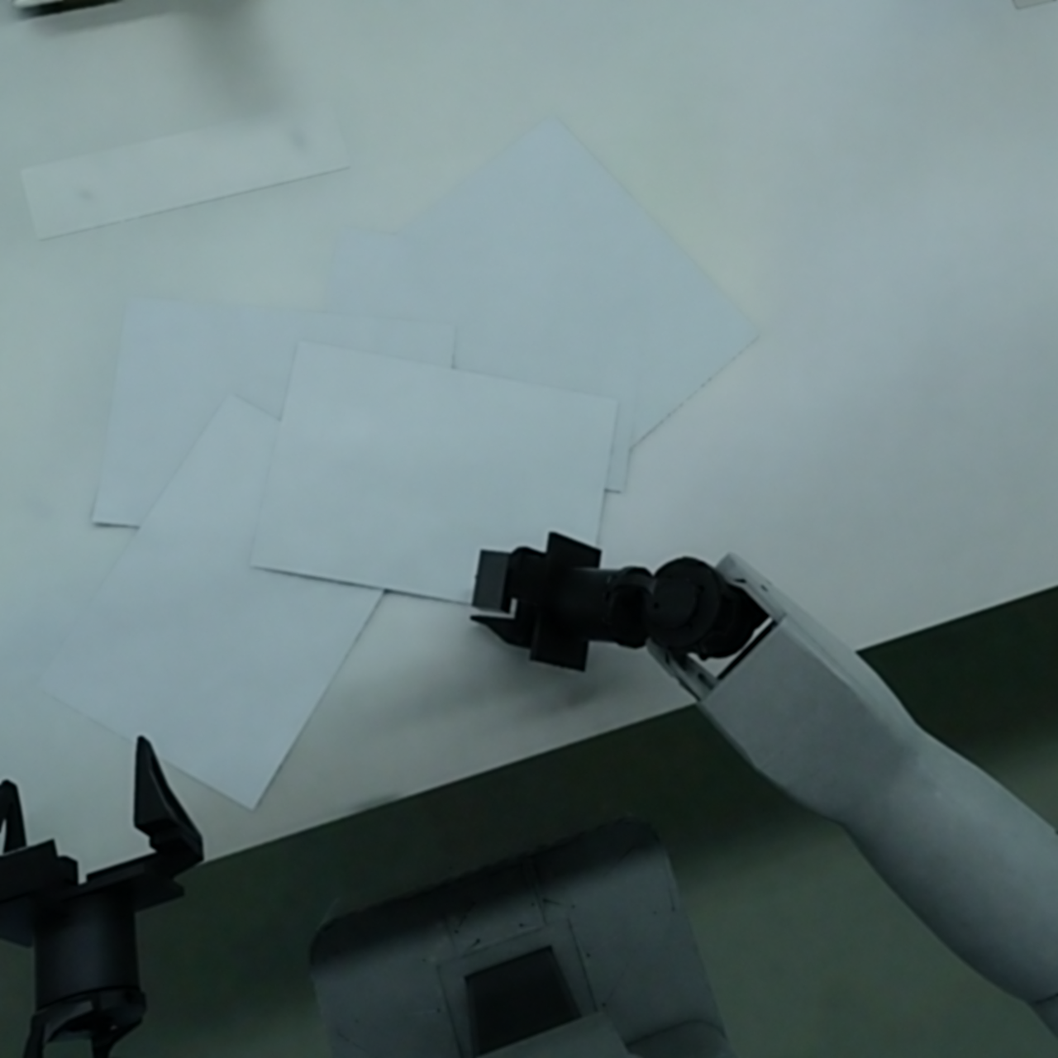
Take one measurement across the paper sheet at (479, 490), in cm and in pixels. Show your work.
True span ≈ 29.6 cm
Opposite edges: (274, 452), (599, 513)
Apparent span = √((599 - 274)² + (513 - 452)²) = 331 px
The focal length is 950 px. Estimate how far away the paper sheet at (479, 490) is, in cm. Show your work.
Distance from the camera = focal length · true span / apparent span = 950 · 29.6 / 331 = 85.0 cm
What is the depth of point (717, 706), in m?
0.649
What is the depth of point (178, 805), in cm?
63.7
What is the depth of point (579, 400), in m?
0.882
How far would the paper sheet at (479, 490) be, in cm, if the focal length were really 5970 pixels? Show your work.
Distance from the camera = focal length · true span / apparent span = 5970 · 29.6 / 331 = 533.9 cm
